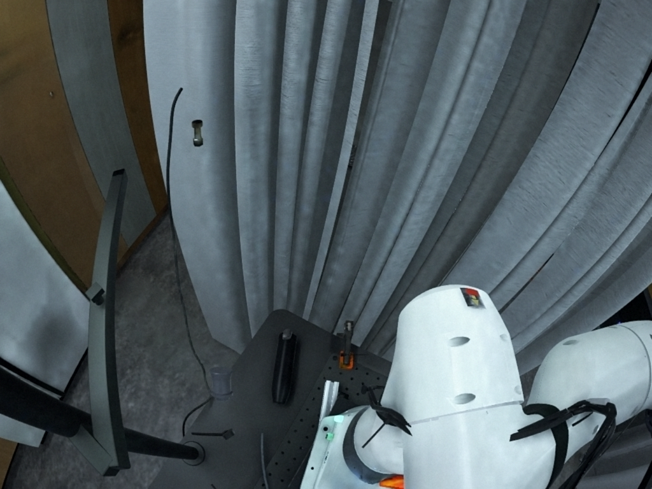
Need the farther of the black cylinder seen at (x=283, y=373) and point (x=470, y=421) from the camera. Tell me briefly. the black cylinder seen at (x=283, y=373)
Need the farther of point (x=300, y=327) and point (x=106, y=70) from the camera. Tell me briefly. point (x=106, y=70)
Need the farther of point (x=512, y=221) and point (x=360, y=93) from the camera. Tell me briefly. point (x=512, y=221)
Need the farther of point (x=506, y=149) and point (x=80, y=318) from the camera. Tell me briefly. point (x=80, y=318)
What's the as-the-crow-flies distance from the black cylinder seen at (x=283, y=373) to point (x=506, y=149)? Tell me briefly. approx 0.660 meters
